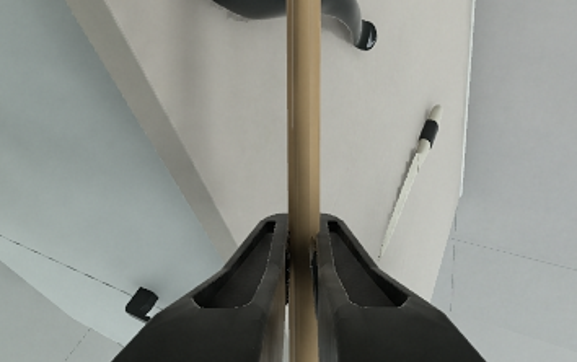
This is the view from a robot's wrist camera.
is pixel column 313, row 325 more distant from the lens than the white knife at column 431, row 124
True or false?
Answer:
False
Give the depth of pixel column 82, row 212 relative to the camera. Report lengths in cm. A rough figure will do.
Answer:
I'd say 33 centimetres.
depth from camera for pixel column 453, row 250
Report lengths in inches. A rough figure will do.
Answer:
Its depth is about 44 inches.
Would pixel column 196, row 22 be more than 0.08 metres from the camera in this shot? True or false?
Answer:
True
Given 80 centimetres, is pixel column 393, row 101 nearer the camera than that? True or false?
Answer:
True
